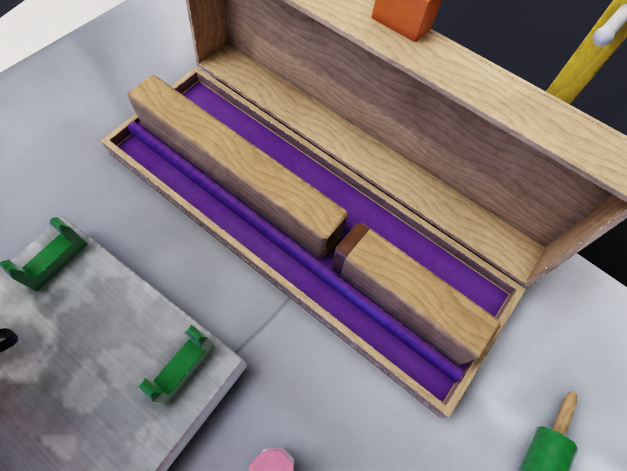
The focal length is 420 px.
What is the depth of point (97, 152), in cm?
27.8
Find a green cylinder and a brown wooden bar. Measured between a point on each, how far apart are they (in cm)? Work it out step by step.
Green cylinder: pixel (539, 451), depth ≈ 20.0 cm
Brown wooden bar: pixel (237, 161), depth ≈ 23.0 cm
Difference in the image plane ≈ 20.5 cm
Depth difference = 23.0 − 20.0 = 3.0 cm
Total distance = √(difference in the image plane² + depth difference²) = √(20.5² + 3.0²) = 20.7 cm
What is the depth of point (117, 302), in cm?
21.3
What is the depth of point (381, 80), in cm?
23.8
